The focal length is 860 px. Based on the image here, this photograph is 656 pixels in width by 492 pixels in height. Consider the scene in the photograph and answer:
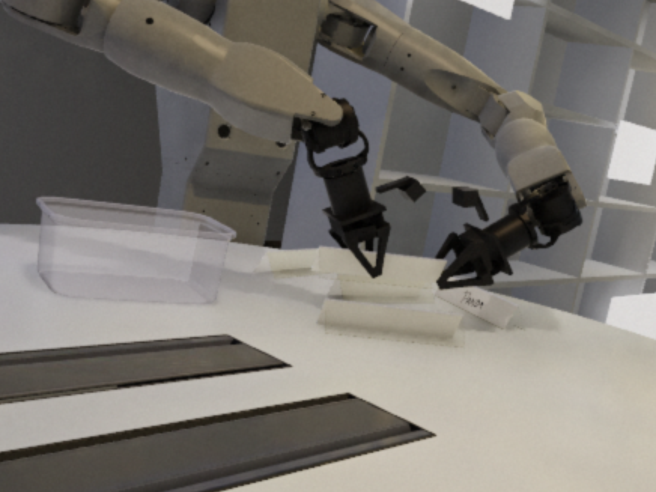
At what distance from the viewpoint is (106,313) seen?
100.7cm

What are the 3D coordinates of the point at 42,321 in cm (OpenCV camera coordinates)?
(-30.8, 8.1, 93.4)

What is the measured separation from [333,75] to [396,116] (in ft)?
1.561

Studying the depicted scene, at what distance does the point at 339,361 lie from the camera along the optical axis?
986mm

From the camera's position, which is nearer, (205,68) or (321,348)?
(321,348)

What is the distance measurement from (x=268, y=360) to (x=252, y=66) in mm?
412

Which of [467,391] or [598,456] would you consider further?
[467,391]

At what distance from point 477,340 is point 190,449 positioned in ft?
2.069

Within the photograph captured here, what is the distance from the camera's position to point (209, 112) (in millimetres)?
1567

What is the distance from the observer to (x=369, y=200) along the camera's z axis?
3.896ft

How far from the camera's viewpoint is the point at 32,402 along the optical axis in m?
0.709

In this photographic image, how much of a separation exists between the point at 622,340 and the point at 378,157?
1.322m

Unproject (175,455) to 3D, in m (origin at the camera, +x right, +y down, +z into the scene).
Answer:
(-0.117, 0.160, 0.657)

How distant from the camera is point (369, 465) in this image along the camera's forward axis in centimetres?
70.5

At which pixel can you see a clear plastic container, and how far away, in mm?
[110, 236], 1042 mm

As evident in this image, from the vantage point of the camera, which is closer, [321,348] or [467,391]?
[467,391]

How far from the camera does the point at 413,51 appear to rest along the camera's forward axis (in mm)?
1712

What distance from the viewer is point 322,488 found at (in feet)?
2.122
